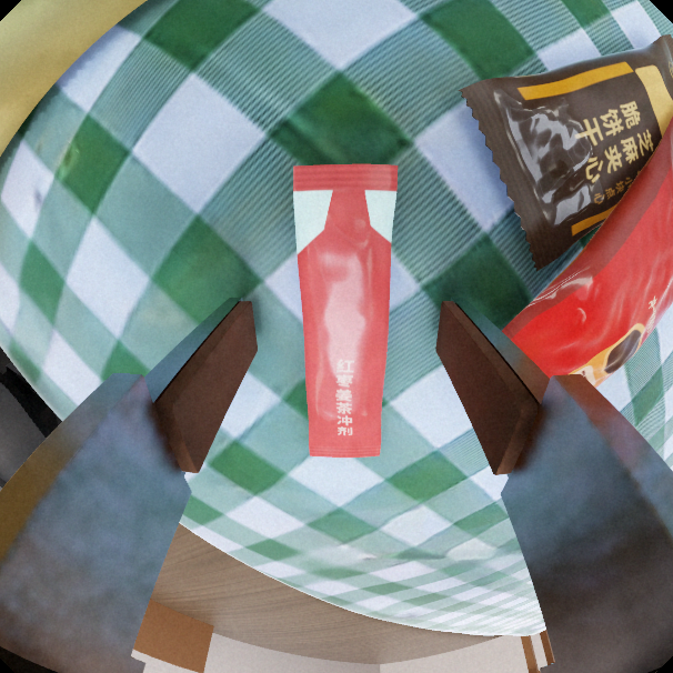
Input: Can you tell how far the red stick sachet at pixel [354, 248] is from the camera?
Output: 3.0 inches
Input: depth from camera for point [375, 253]
Output: 3.0 inches
Input: Point [310, 221] — depth?
Output: 2.9 inches
Input: Report the depth value at point [93, 397].
Output: 1.3 inches
Input: Point [76, 421] — depth?
Output: 1.1 inches
Input: Need depth of point [377, 192] from the camera.
Output: 2.9 inches
